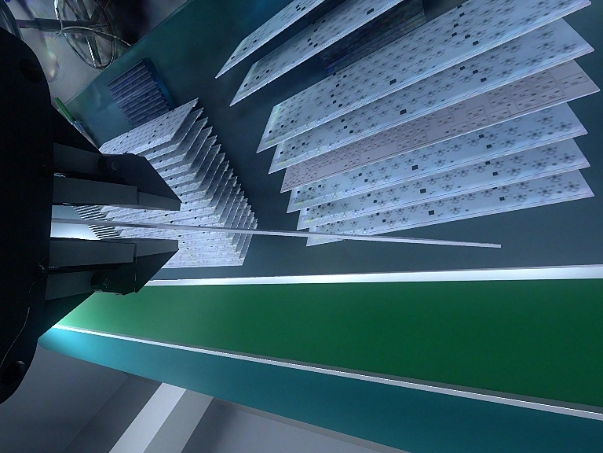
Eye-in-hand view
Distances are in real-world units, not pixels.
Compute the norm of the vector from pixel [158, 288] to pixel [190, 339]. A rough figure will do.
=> Around 35 centimeters
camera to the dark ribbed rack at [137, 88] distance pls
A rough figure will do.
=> Around 57 centimeters
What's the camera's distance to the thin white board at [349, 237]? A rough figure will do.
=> Around 13 centimeters
